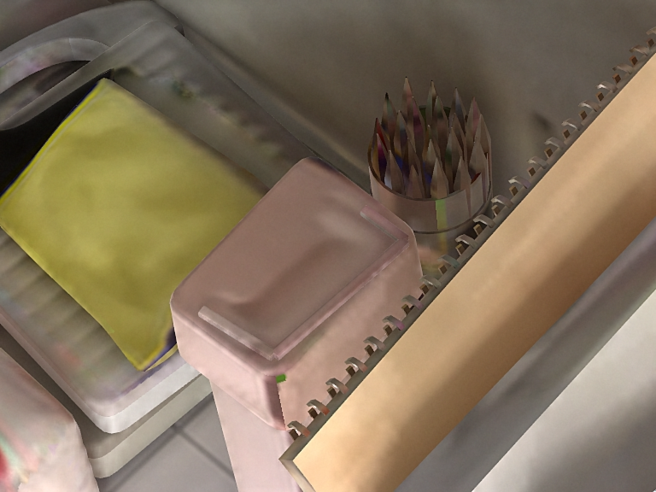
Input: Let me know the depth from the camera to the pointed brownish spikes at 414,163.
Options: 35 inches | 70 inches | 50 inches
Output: 35 inches
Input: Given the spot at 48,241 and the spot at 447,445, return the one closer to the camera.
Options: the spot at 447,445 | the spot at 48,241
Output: the spot at 447,445
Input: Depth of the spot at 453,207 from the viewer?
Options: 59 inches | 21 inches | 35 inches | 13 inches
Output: 35 inches
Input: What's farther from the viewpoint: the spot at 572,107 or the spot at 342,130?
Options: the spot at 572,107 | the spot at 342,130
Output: the spot at 342,130
